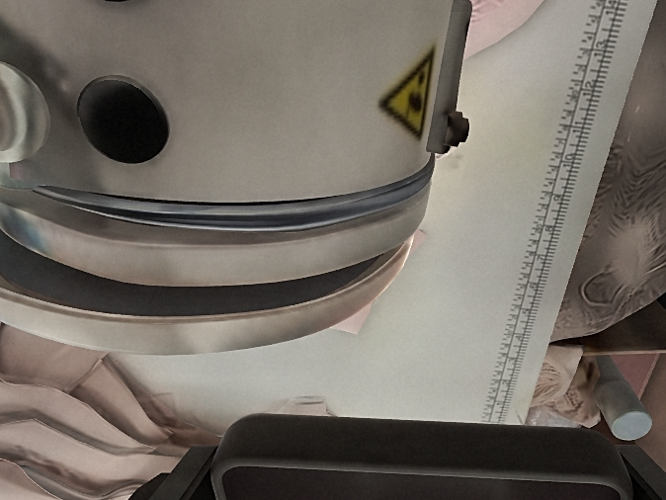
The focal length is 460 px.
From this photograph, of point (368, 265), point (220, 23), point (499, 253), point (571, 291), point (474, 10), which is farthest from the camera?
point (571, 291)

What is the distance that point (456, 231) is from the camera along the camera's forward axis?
34.8cm

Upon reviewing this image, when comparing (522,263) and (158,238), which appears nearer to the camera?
(158,238)

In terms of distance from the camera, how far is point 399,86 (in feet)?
0.307

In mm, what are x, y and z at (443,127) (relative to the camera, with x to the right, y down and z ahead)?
(28, -31, 113)

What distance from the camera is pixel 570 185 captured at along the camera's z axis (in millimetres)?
320

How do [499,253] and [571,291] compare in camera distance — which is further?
[571,291]

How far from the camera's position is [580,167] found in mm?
313

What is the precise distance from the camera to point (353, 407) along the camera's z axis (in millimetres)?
440

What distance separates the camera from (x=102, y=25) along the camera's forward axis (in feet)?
0.251

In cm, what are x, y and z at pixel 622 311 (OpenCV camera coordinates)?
(33.6, 7.2, 50.4)

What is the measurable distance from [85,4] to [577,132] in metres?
0.312

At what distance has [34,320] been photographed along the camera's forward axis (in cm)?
9.7

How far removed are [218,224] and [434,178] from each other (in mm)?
263

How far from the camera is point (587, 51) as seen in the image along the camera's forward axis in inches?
10.98

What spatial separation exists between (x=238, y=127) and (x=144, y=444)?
16.54 inches

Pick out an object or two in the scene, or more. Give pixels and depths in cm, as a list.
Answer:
- pale blue-grey cylinder [623,412]: 67.5 cm

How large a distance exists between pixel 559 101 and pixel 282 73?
278 millimetres
